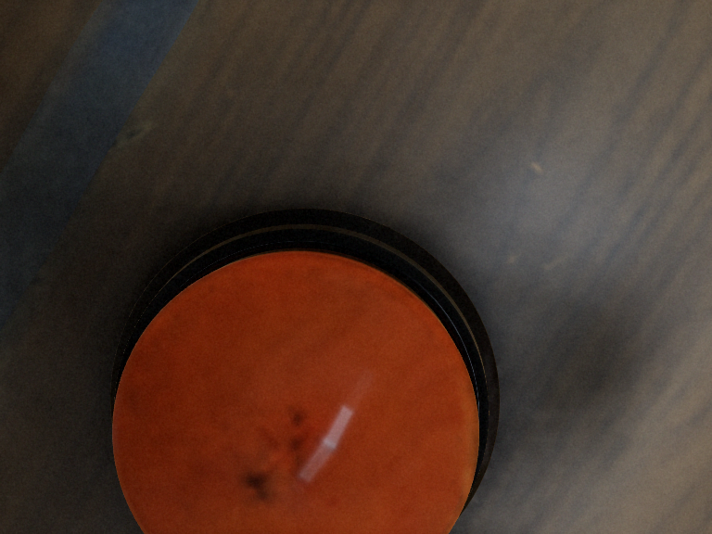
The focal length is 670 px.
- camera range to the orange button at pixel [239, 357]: 12.0 centimeters
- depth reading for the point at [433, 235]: 15.9 centimeters
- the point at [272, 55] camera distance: 15.6 centimeters
